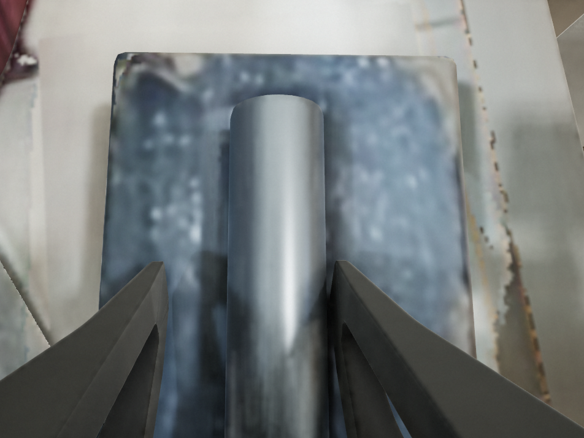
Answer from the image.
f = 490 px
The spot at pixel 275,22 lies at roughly 18.7cm from the camera.
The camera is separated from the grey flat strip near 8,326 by 15.7cm.
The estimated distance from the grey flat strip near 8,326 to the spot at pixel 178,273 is 7.7cm.
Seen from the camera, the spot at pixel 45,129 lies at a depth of 17.3cm.
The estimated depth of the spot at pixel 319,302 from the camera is 10.6cm.
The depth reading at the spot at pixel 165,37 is 18.3cm.
